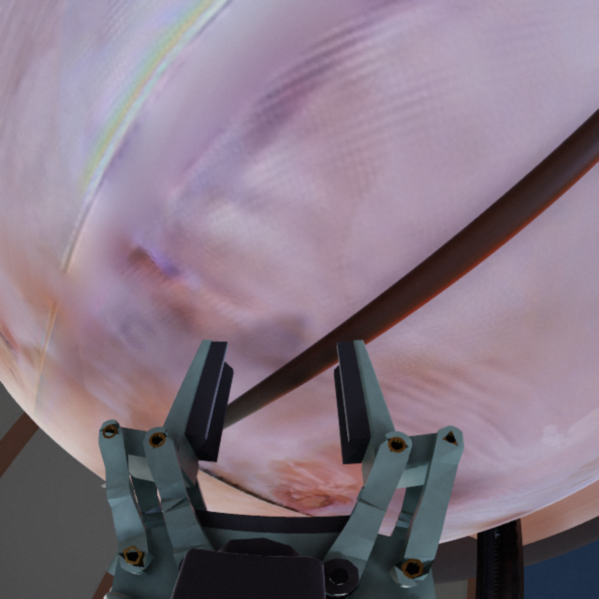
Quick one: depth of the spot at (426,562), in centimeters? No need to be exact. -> 6 centimeters or so.
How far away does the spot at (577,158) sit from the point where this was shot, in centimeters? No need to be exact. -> Approximately 8 centimeters.
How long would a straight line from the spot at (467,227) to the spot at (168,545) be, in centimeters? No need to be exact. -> About 16 centimeters.
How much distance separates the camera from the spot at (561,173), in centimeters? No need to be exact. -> Close to 9 centimeters.
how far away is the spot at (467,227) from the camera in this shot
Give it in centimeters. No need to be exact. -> It's about 12 centimeters away.
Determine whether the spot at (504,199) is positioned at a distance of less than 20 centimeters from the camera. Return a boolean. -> True
